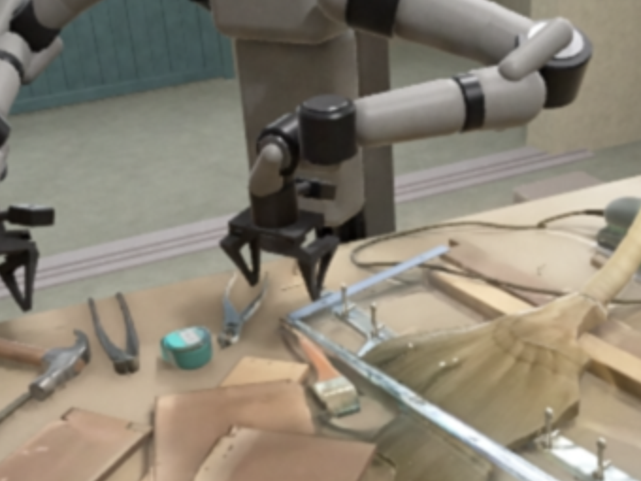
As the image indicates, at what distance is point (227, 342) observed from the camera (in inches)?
50.55

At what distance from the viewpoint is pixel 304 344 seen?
1.260 m

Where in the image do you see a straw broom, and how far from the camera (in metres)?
(464,372), 1.124 metres

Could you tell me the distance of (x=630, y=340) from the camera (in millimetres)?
1206

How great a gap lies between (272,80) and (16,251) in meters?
0.449

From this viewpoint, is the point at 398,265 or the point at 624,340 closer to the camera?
the point at 624,340

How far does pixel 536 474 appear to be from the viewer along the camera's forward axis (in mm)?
948

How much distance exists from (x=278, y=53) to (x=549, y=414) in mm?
693

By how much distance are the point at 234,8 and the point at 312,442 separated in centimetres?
67.0

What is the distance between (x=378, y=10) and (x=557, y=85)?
0.755 ft

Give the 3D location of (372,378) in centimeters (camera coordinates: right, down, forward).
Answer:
(6.0, 15.9, 114.6)

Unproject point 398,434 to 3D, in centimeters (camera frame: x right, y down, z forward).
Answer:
(8.5, 20.9, 106.1)

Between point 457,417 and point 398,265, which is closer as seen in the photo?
point 457,417

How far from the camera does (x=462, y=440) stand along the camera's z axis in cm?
101.5

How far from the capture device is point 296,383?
1.163 m

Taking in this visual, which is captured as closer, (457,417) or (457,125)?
(457,417)

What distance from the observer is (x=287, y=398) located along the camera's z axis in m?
1.134

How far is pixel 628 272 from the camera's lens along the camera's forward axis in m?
1.235
